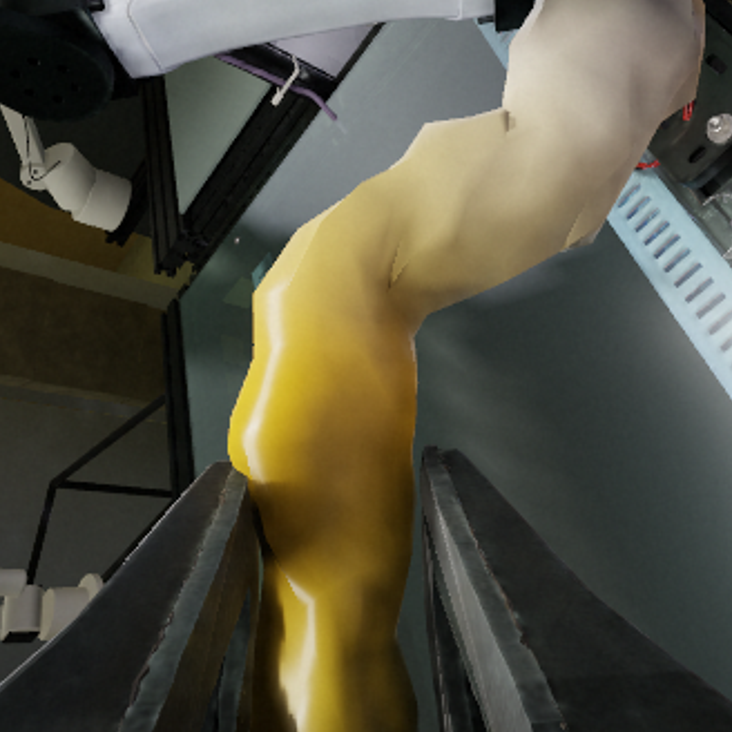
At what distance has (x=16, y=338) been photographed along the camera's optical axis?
5.311ft

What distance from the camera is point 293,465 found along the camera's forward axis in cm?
8.6

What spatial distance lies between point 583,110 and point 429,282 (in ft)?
0.099

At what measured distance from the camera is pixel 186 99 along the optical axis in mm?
1068

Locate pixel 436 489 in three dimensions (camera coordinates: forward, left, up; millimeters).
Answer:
(82, -8, -12)

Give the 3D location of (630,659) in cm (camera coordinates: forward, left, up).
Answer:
(5.5, -1.8, -1.9)

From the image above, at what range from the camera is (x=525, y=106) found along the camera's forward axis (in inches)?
3.68

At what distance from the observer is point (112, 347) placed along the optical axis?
5.781 feet

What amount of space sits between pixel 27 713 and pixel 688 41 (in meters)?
0.104

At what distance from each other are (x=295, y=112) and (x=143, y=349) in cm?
108.8

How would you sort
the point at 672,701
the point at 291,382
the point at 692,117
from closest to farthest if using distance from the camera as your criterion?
the point at 672,701, the point at 291,382, the point at 692,117

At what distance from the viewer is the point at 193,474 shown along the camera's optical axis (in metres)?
0.818

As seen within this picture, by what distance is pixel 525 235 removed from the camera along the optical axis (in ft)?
0.308

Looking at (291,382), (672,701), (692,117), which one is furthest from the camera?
(692,117)

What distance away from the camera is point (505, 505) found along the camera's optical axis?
3.08 inches

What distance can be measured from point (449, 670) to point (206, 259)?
85.2 centimetres

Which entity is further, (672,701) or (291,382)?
(291,382)

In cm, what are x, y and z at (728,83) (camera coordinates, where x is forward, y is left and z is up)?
(36.1, -19.0, 14.9)

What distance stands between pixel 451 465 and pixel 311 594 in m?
0.021

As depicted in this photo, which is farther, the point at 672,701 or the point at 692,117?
the point at 692,117

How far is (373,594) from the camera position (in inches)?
3.40

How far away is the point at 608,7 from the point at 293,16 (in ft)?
0.969

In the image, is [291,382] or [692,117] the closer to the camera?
[291,382]
